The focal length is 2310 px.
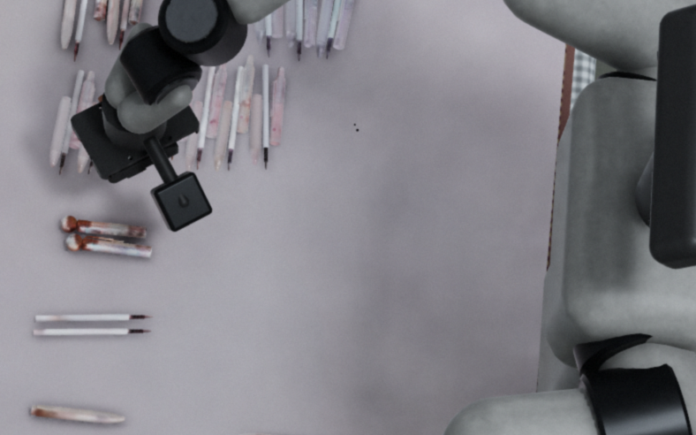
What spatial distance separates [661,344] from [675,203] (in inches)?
6.66

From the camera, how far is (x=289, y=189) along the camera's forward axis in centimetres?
223.8

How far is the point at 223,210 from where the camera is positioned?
7.306 feet

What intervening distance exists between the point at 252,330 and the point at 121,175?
20.6 centimetres

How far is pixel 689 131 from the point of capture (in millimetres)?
1499

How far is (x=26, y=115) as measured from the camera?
7.377 ft

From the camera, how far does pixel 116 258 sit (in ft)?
7.232

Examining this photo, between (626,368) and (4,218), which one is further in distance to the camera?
(4,218)

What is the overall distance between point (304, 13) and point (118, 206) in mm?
273

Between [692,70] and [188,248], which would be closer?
[692,70]

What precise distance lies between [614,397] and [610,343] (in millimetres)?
44

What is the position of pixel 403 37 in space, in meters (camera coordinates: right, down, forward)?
(0.055, -0.179, 2.299)

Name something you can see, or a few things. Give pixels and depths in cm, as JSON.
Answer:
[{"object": "pen barrel", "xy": [114, 3], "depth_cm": 228.1}]

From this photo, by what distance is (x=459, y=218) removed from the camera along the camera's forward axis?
7.342 feet

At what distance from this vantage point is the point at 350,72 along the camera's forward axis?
7.491ft

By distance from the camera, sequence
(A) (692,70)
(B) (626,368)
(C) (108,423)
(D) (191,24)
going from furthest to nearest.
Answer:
(C) (108,423) > (D) (191,24) > (B) (626,368) > (A) (692,70)

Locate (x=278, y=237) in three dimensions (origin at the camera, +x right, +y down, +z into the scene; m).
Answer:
(-0.067, 0.019, 2.221)

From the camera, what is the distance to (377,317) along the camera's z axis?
86.59 inches
